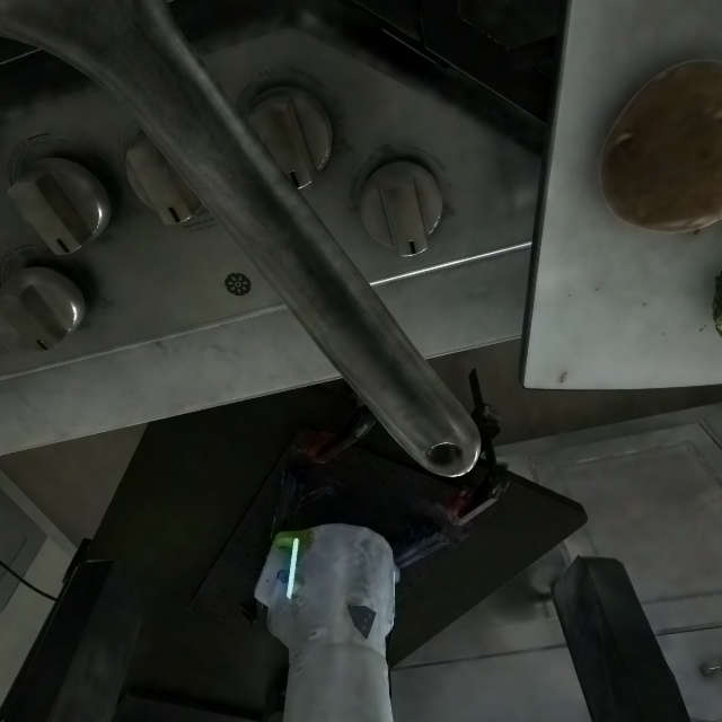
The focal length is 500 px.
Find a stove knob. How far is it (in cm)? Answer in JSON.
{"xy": [87, 209], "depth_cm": 25.6}
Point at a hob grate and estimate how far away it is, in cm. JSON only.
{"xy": [528, 82], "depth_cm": 21.7}
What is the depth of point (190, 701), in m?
1.02
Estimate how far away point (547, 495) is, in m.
0.68
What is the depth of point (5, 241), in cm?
29.0
